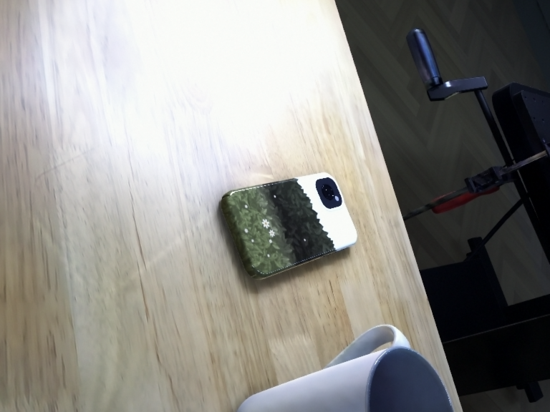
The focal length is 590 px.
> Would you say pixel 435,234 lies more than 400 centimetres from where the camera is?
nope
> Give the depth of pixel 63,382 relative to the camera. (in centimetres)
approximately 33.3 centimetres
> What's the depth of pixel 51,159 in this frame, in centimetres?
approximately 38.0 centimetres
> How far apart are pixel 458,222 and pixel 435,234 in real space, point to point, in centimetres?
approximately 20.5 centimetres
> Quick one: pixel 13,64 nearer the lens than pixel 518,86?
yep
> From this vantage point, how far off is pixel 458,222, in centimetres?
approximately 220.6 centimetres
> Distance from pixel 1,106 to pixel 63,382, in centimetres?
approximately 17.5 centimetres
